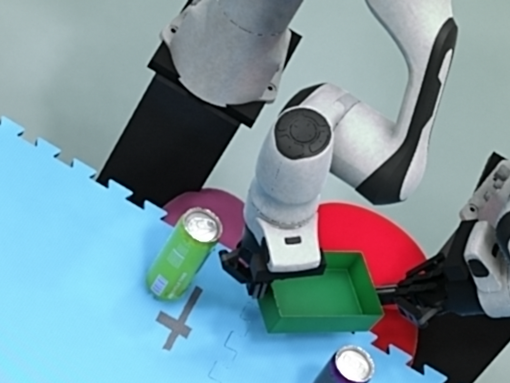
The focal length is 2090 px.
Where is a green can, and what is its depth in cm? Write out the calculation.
Pixel: (178, 273)
Endpoints: (165, 242), (202, 266)
Apparent size = sqrt((202 - 165)^2 + (266 - 242)^2) = 44 px
Actual size ≈ 5.8 cm
Distance from the camera = focal length * actual size / apparent size = 2090 * 5.8 / 44 = 275.5 cm
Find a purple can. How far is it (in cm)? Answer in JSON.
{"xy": [351, 359], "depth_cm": 269.2}
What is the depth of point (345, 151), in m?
2.544
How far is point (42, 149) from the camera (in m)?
2.870
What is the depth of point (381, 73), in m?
3.831
